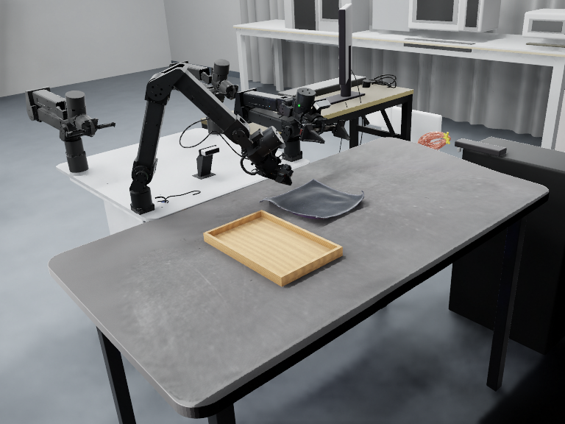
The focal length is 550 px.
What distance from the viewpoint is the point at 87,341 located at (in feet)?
7.594

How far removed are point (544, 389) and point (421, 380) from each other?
42.5 cm

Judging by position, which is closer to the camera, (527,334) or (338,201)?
(338,201)

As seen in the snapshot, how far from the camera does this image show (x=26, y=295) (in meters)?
2.673

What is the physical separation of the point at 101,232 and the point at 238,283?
87.83 inches

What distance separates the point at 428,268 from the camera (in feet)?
4.217

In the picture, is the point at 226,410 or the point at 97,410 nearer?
the point at 226,410

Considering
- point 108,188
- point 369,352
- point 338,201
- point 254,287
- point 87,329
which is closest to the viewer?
point 254,287

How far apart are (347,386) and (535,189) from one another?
3.098 ft

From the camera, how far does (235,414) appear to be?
1.900 m

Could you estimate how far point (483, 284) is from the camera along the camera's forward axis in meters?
2.197

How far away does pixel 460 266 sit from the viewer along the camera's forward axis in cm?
225.7

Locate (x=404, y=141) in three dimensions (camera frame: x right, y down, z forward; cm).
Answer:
(48.2, -27.6, 214.9)

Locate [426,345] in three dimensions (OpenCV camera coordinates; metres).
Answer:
(0.573, 0.532, 2.179)

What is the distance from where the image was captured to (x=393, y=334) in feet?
7.392

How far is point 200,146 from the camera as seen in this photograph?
2218 millimetres

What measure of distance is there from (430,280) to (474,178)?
3.101 feet
